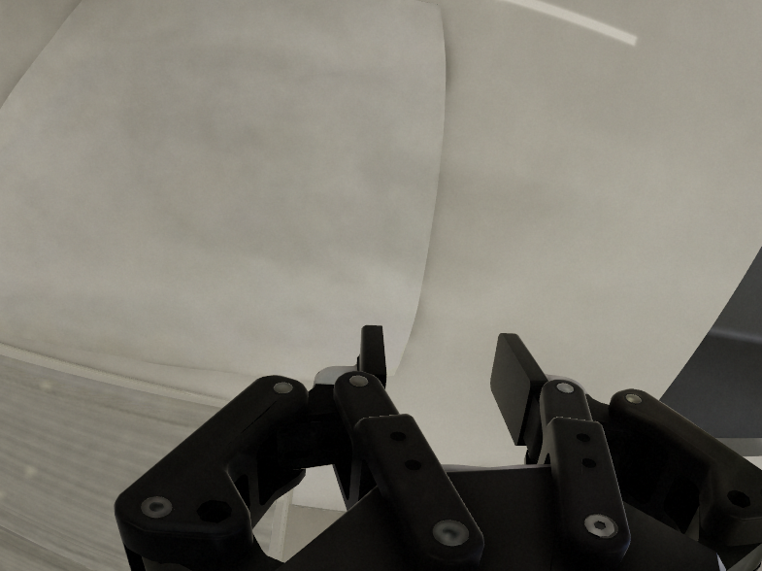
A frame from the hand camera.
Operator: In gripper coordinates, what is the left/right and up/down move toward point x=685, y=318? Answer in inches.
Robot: 5.6 to the right, then 0.5 down
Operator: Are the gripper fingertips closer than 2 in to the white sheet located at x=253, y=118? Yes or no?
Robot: no
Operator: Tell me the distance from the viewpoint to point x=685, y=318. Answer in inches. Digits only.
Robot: 9.0
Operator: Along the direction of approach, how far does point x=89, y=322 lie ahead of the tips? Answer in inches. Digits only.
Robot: 2.5
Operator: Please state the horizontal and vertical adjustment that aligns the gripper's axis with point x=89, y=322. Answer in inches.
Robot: 6.6 to the left, then 0.7 down
